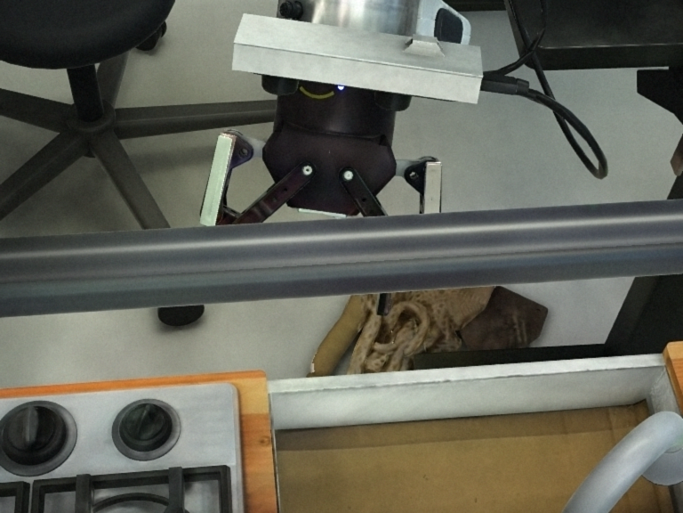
The image puts the spot at pixel (x=135, y=204) at a depth of 5 feet.
The distance between the lens and the stool seen at (x=55, y=33) is 4 feet.
The 3D distance between the stool seen at (x=55, y=33) and the stove knob seen at (x=36, y=431) comes to 2 feet.
